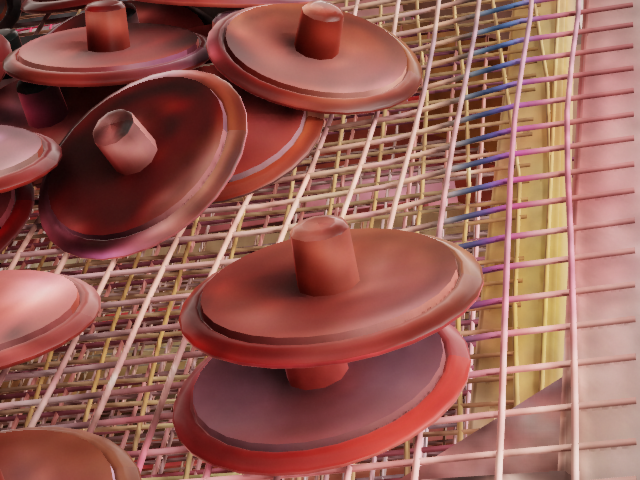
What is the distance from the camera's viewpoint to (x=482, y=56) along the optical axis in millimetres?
697

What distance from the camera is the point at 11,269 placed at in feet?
1.622

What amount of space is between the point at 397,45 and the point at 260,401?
203mm

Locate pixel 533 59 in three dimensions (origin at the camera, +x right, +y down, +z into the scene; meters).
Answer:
(0.068, -0.057, 0.538)

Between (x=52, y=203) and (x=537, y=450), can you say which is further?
(x=52, y=203)

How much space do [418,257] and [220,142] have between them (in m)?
0.113

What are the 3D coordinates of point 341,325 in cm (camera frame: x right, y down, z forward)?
(0.5, 1.8, 36.6)

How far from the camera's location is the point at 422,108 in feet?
1.751

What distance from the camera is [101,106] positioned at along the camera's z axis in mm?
524

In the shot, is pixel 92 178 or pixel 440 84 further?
pixel 440 84

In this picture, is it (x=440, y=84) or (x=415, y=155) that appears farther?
(x=440, y=84)

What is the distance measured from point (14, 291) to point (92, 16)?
124 mm

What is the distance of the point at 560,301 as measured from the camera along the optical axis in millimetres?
525

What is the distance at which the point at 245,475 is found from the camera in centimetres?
37.1

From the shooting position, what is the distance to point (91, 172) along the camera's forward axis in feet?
1.666

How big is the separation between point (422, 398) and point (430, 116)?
29.1 cm

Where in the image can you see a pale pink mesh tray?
(598, 342)

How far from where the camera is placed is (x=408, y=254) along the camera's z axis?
0.397m
